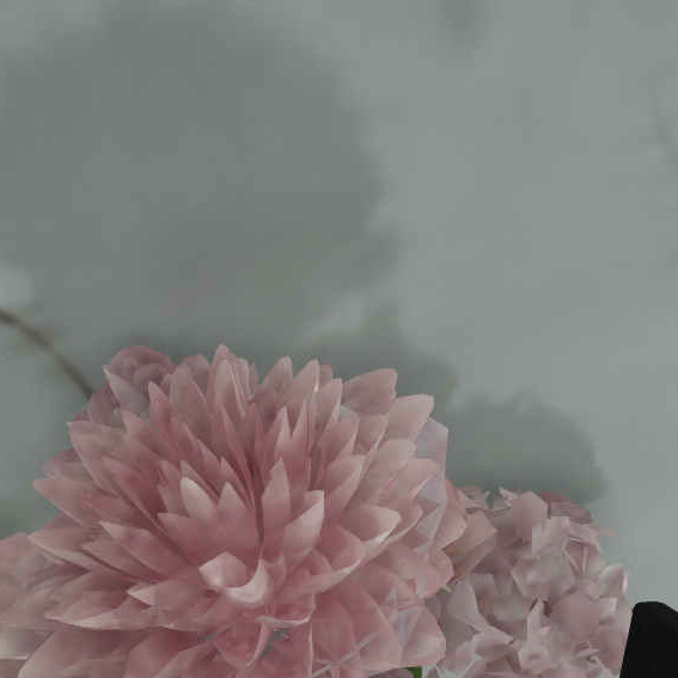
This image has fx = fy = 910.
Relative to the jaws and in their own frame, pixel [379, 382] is 1.6 centimeters right, 0.9 centimeters up and 5.0 centimeters forward.
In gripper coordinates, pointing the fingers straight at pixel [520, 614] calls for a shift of 4.4 centimeters right and 4.0 centimeters down.
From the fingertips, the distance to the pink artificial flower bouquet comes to 1.5 centimeters.
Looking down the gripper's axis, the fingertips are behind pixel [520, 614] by 4.8 centimeters.
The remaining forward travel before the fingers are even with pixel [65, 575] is 2.5 centimeters.
